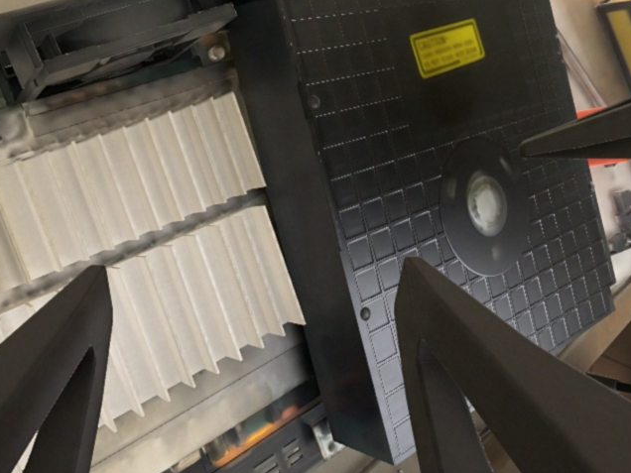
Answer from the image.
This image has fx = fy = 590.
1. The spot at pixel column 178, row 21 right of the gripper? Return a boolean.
false
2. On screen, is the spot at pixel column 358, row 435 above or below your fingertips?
below
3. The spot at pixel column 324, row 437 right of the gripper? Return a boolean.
true
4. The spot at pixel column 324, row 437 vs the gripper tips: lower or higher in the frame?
lower
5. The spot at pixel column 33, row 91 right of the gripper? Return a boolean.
false
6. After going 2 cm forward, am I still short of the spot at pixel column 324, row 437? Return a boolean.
true
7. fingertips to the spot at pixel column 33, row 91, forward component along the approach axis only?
7.4 cm
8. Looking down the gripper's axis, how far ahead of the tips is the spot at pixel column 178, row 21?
9.0 cm
